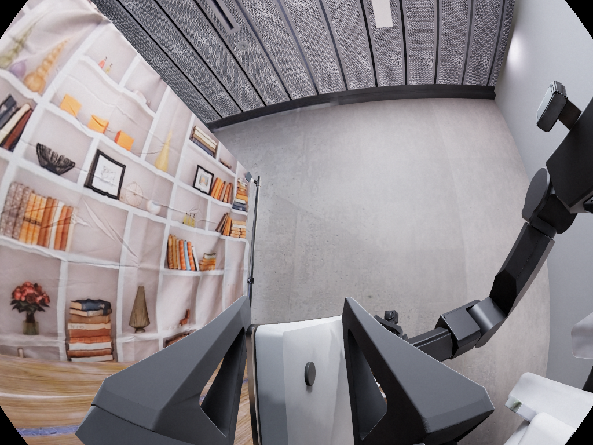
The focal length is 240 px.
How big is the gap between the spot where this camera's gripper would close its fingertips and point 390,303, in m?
1.04

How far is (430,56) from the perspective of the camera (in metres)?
1.03

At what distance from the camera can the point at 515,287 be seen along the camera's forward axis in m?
0.37

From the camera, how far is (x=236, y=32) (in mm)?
1047

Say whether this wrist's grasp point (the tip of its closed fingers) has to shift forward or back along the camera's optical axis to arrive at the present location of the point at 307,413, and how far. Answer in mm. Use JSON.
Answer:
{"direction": "back", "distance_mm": 24}

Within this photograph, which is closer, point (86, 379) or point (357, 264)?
point (86, 379)

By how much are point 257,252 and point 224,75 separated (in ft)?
3.90

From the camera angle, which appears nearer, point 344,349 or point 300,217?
point 344,349

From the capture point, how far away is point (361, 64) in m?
1.21

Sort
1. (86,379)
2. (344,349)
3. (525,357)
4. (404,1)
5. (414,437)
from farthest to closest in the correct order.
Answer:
(404,1)
(525,357)
(86,379)
(344,349)
(414,437)

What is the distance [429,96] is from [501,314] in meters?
1.43

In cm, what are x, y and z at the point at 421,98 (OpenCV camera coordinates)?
(84.7, -83.9, 131.9)

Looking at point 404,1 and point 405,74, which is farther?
point 405,74

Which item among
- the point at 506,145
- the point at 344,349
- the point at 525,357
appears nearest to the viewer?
the point at 344,349

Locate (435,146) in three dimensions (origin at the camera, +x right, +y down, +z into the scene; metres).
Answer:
(0.801, -0.440, 1.182)

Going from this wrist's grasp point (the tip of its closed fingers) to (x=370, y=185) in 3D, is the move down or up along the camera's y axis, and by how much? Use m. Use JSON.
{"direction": "up", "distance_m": 0.238}

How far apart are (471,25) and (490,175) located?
86.7cm

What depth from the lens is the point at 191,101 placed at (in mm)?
1583

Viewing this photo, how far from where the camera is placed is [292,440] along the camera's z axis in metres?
0.07

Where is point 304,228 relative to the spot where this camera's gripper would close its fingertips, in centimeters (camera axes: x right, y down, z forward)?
(4.5, -1.0, 118.1)

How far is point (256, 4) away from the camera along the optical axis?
0.88 meters

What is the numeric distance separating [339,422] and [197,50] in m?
1.72

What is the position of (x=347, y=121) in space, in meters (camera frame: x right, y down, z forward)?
(0.334, -0.654, 1.447)

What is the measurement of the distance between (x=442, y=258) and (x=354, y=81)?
1189mm

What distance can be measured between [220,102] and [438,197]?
63.70 inches

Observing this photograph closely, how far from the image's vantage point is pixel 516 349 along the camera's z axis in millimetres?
673

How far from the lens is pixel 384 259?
3.550 ft
